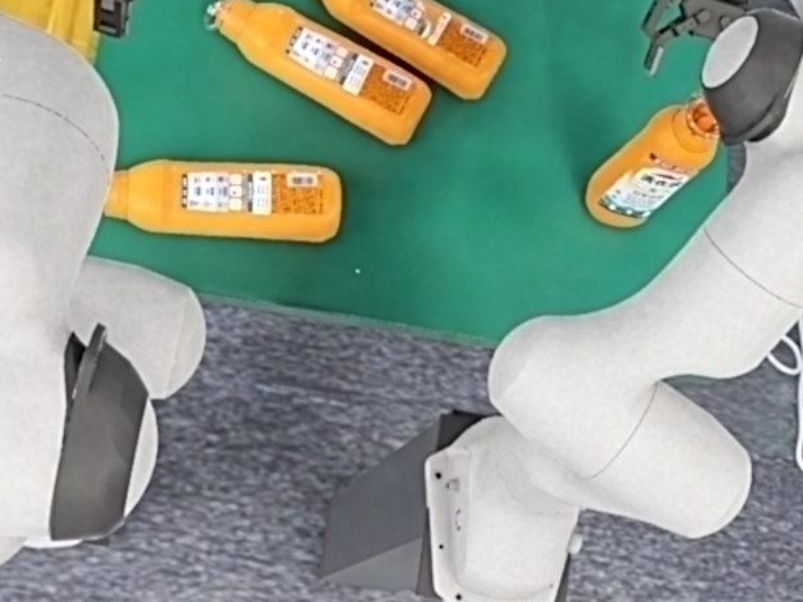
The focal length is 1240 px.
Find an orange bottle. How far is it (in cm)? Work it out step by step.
Position in the image: (299, 201)
Opposite edges: (221, 235), (225, 163)
Apparent span = √((225 - 221)² + (235 - 163)²) = 72 px
Real span ≈ 8.5 cm
Distance = focal length · real span / apparent span = 1240 · 8.5 / 72 = 146.4 cm
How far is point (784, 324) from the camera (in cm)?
101.2
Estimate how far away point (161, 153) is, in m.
1.50
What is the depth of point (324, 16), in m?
1.62
